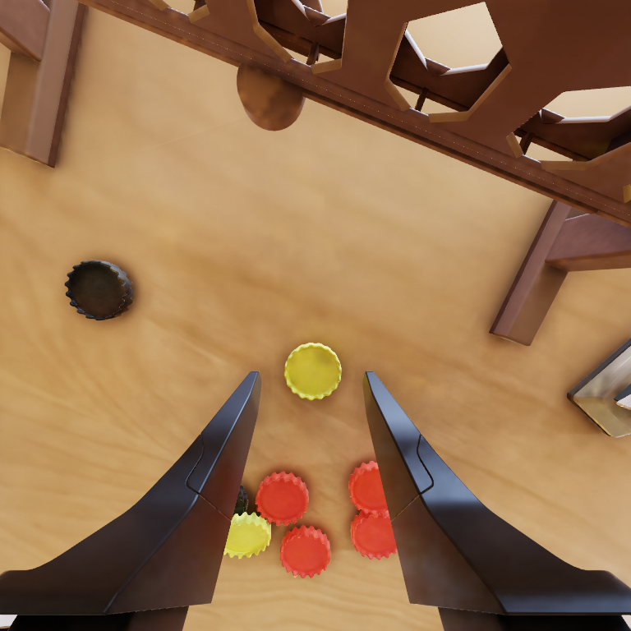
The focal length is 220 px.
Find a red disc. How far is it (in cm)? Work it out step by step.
Position in the image: (311, 559)
Endpoints: (280, 551), (330, 551)
Span in the image = 330 − 280 = 50 px
Physical span ≈ 3.1 cm
Distance = focal length × physical span / span in the image = 220 × 3.1 / 50 = 13.6 cm
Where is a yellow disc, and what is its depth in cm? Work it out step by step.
Position in the image: (307, 365)
Endpoints: (313, 342), (313, 400)
Span in the image = 400 − 342 = 58 px
Physical span ≈ 3.3 cm
Distance = focal length × physical span / span in the image = 220 × 3.3 / 58 = 12.5 cm
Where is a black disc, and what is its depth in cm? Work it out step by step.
Position in the image: (97, 280)
Endpoints: (68, 290), (132, 290)
Span in the image = 132 − 68 = 64 px
Physical span ≈ 3.3 cm
Distance = focal length × physical span / span in the image = 220 × 3.3 / 64 = 11.3 cm
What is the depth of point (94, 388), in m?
0.129
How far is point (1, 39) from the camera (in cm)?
9.0
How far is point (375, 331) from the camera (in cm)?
12.4
